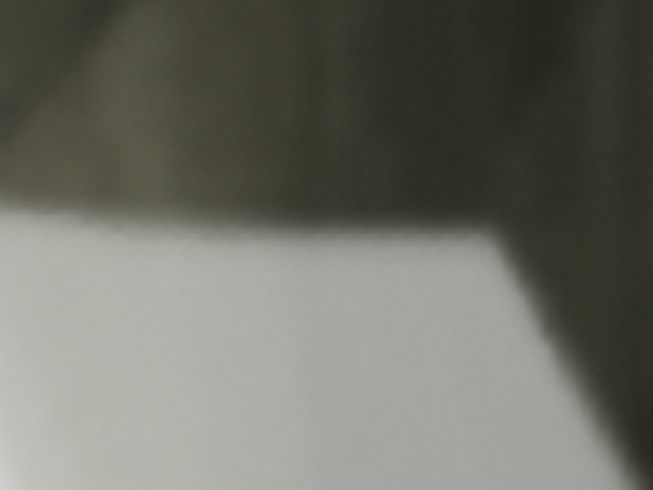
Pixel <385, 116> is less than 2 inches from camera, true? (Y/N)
Y
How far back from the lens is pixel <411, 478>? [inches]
0.9
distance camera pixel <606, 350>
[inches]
0.8
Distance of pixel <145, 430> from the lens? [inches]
1.0
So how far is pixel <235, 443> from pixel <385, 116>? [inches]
0.3
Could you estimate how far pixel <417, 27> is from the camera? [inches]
0.7
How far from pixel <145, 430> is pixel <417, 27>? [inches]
0.4
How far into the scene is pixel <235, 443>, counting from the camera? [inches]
0.9
